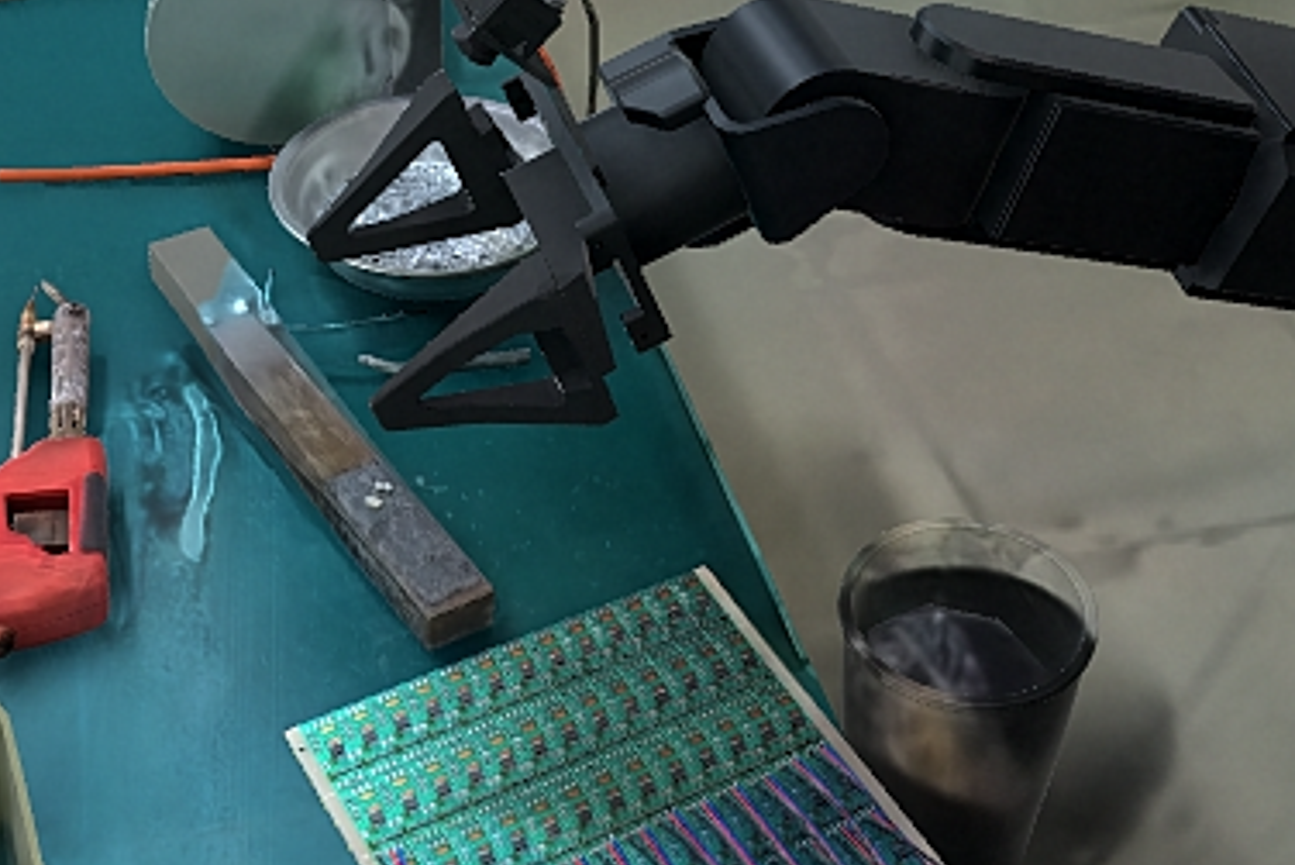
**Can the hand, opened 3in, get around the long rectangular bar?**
yes

